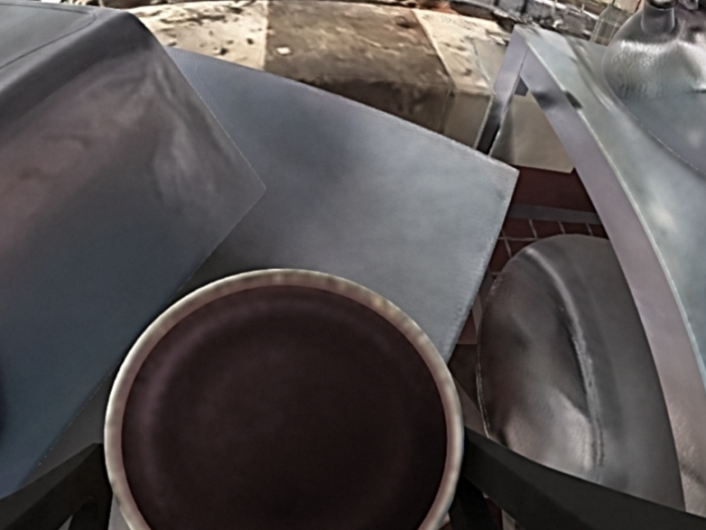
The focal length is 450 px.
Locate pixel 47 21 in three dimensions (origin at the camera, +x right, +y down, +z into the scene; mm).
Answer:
(-116, -98, 127)

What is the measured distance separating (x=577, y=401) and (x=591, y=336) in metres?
0.058

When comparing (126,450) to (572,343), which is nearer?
(126,450)

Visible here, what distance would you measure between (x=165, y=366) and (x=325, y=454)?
3.9cm

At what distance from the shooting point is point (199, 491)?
0.075 metres

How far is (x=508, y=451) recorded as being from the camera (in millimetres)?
85

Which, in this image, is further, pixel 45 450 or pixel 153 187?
pixel 153 187

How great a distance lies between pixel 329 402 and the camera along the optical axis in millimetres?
90

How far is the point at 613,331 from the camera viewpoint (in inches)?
13.32

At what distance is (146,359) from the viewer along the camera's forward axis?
3.50 inches

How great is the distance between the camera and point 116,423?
0.078 m

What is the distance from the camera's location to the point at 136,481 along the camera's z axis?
74mm

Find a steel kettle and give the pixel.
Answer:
[704, 88]

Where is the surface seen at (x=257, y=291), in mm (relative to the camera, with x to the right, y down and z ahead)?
(-22, 6, 103)

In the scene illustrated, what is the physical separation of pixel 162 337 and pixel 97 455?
0.036 meters

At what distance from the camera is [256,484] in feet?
0.255

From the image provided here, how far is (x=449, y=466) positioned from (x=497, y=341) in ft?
1.012
